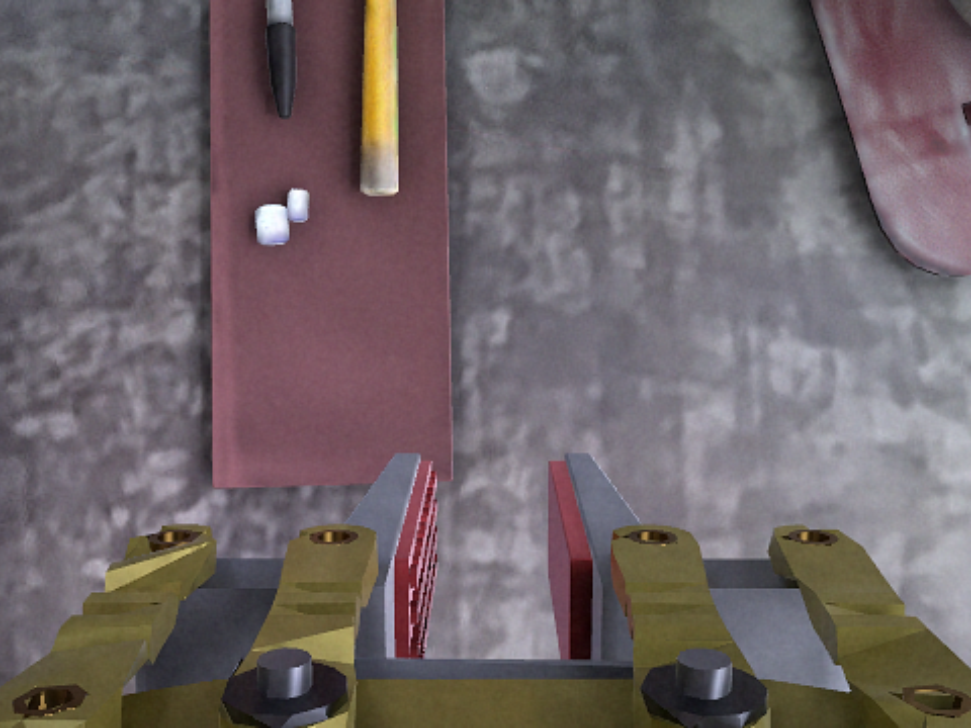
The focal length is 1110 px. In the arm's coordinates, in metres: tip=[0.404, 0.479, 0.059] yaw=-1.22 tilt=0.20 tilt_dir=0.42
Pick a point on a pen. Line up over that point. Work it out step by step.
Pen: at (280, 79)
Where the gripper would land: (498, 480)
Error right in the picture ≈ -0.062 m
Error up in the picture ≈ 0.113 m
Picture right, in the arm's axes = (cos(yaw), sin(yaw)) = (cos(-1.22), sin(-1.22)) = (0.344, -0.939)
Picture up, in the arm's axes = (-sin(yaw), cos(yaw)) = (0.939, 0.344)
Move = error right · picture right + error up · picture up = -0.062 · (0.344, -0.939) + 0.113 · (0.939, 0.344) = (0.085, 0.097) m
New position = tip + move = (0.404, 0.479) + (0.085, 0.097) = (0.489, 0.576) m
Length of the move = √(0.085² + 0.097²) = 0.129 m
Lined up already (within 0.02 m)? 0.129 ≥ 0.02, so no
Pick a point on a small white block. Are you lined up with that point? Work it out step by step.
Small white block: at (266, 227)
Where the gripper would land: (498, 480)
Error right in the picture ≈ -0.065 m
Error up in the picture ≈ 0.072 m
Picture right, in the arm's axes = (cos(yaw), sin(yaw)) = (cos(-1.22), sin(-1.22)) = (0.344, -0.939)
Picture up, in the arm's axes = (-sin(yaw), cos(yaw)) = (0.939, 0.344)
Move = error right · picture right + error up · picture up = -0.065 · (0.344, -0.939) + 0.072 · (0.939, 0.344) = (0.045, 0.086) m
New position = tip + move = (0.404, 0.479) + (0.045, 0.086) = (0.449, 0.565) m
Length of the move = √(0.045² + 0.086²) = 0.097 m
Lined up (within 0.02 m)? 0.097 ≥ 0.02, so no
